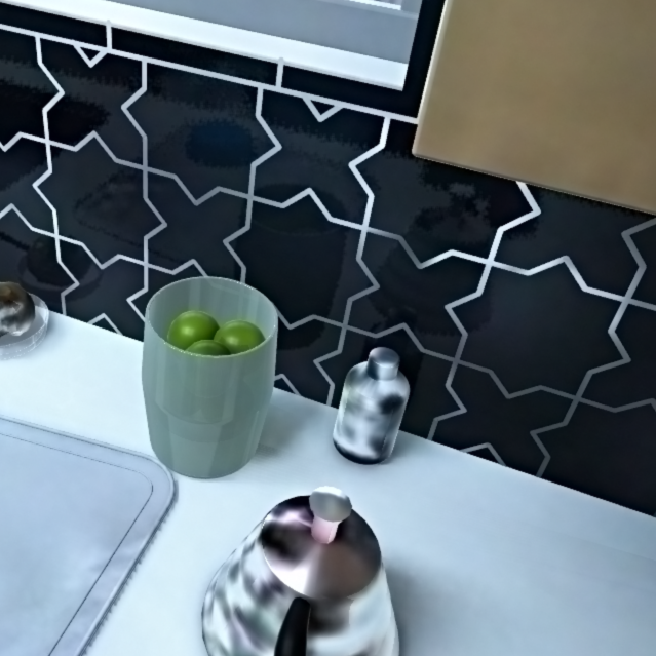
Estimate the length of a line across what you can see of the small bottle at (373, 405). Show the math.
Actual size ~ 5.9 cm
Edge pixels: (340, 397), (403, 413)
Apparent size = sqrt((403 - 340)**2 + (413 - 397)**2) = 65 px
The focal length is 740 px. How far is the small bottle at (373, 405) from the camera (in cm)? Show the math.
Distance from the camera = focal length * actual size / apparent size = 740 * 5.9 / 65 = 67.2 cm
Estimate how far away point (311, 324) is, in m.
0.73
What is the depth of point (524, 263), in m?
0.60
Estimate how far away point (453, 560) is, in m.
0.64
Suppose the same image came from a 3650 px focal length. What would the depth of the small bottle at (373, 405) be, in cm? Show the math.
Distance from the camera = focal length * actual size / apparent size = 3650 * 5.9 / 65 = 331.3 cm
